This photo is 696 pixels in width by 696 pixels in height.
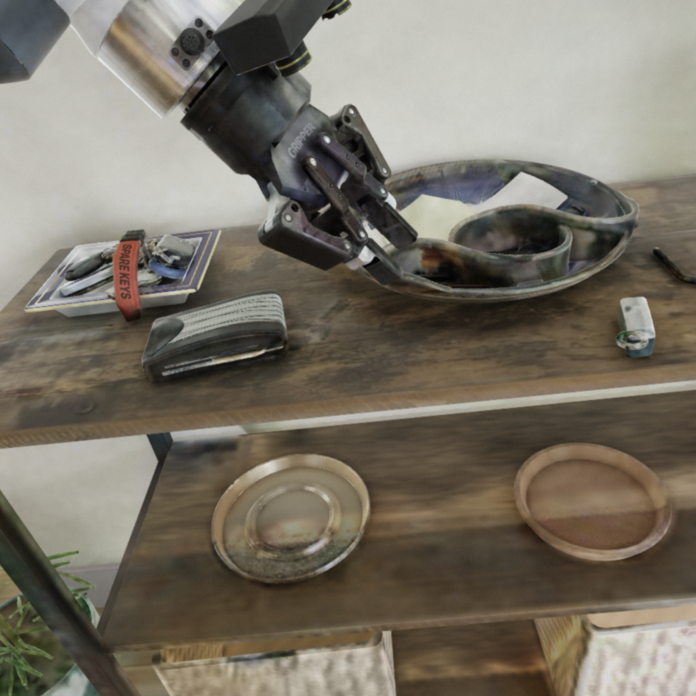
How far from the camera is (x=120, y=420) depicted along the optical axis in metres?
0.436

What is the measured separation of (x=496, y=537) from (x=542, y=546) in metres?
0.053

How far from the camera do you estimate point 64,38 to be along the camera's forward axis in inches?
24.71

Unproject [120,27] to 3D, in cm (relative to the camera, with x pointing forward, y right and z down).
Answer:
(32.2, -12.1, -17.0)

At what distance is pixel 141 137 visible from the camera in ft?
2.239

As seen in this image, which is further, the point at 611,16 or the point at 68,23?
the point at 611,16

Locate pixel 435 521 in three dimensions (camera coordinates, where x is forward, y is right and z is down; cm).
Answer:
(73.2, 11.1, 21.8)

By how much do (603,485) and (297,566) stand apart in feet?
1.298

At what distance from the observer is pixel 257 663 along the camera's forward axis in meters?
0.688

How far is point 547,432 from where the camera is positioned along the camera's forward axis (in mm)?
835

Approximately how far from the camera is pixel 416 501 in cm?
76.2

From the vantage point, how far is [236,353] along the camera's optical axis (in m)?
0.472

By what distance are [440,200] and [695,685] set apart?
2.188 ft

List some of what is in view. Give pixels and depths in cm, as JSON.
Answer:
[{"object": "metal dish", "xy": [294, 505], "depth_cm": 77.8}, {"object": "brown saucer", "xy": [633, 514], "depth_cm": 69.1}, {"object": "small rectangular block", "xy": [632, 336], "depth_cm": 41.1}]

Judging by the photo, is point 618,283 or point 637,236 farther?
point 637,236

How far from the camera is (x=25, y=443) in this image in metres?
0.446

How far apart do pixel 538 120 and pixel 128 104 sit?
18.07 inches

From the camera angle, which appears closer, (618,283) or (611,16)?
(618,283)
